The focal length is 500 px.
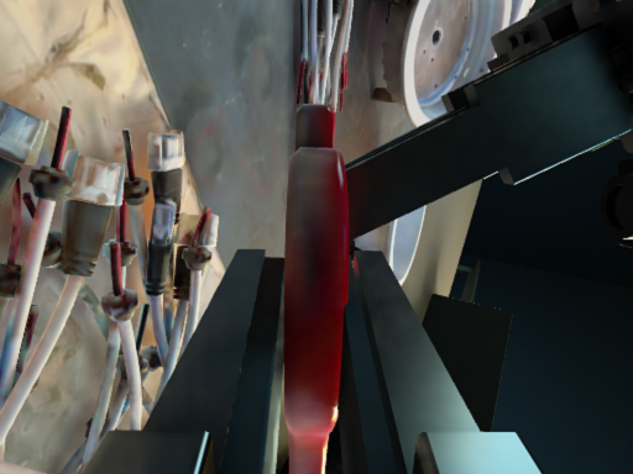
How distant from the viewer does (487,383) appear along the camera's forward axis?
0.881 metres

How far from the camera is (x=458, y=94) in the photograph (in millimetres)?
130

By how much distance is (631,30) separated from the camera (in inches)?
3.96

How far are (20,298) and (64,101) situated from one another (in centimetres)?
5.5

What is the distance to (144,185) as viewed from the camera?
162 mm

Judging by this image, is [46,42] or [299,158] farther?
[46,42]

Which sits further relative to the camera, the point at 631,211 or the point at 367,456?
the point at 631,211

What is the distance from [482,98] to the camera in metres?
0.111

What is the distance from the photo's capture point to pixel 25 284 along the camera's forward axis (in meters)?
0.125

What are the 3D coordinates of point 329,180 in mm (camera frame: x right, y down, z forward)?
(2, -7, 60)

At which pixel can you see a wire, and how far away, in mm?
(50, 188), 124 mm

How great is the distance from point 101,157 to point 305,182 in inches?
4.67

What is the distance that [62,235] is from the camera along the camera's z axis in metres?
0.136

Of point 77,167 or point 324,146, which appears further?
point 77,167

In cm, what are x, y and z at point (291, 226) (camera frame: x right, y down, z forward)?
(-0.3, -0.1, 5.7)

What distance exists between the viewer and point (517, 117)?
0.367ft

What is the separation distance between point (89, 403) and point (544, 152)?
162 mm

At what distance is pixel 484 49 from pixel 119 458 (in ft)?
1.525
